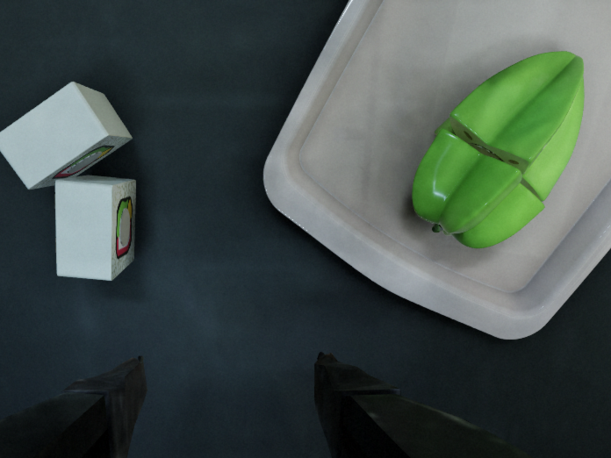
### The white block at x=74, y=142 width?
To grasp the white block at x=74, y=142, the gripper must open about 48 millimetres.

### The green starfruit at x=494, y=203 width?
To grasp the green starfruit at x=494, y=203, the gripper must open about 47 millimetres.

### From this vantage point, how far off is the small white block at x=89, y=232?
The camera is separated from the small white block at x=89, y=232 by 174 millimetres.

